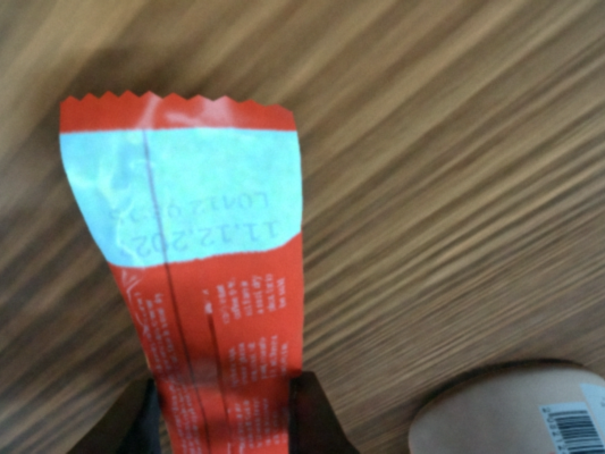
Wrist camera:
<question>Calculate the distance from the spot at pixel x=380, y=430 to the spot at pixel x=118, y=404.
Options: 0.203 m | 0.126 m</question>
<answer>0.126 m</answer>
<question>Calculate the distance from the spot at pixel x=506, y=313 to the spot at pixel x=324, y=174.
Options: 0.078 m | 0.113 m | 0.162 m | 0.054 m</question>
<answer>0.078 m</answer>
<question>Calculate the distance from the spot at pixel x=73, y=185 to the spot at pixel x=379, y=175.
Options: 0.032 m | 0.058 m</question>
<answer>0.058 m</answer>
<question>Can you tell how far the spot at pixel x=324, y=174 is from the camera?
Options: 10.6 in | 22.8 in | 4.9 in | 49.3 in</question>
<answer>4.9 in</answer>
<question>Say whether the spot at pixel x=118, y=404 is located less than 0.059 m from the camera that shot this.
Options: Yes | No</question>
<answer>No</answer>
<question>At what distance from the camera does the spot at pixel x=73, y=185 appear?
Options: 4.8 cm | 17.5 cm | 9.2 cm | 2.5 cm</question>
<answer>9.2 cm</answer>
